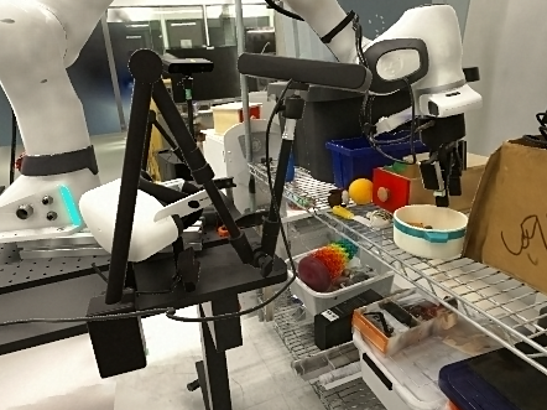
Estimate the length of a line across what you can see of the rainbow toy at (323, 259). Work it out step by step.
Real size ≈ 13.6 cm
Opposite edges: (314, 252), (341, 273)
Size in pixels = sqrt((341 - 314)^2 + (273 - 252)^2) = 34 px
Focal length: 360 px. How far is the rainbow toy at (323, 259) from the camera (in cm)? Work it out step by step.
Depth = focal length * real size / size in pixels = 360 * 13.6 / 34 = 144.0 cm
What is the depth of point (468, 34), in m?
1.55
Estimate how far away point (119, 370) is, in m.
0.47
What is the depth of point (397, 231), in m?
0.68
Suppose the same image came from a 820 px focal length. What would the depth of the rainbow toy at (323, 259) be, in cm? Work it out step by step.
Depth = focal length * real size / size in pixels = 820 * 13.6 / 34 = 328.0 cm
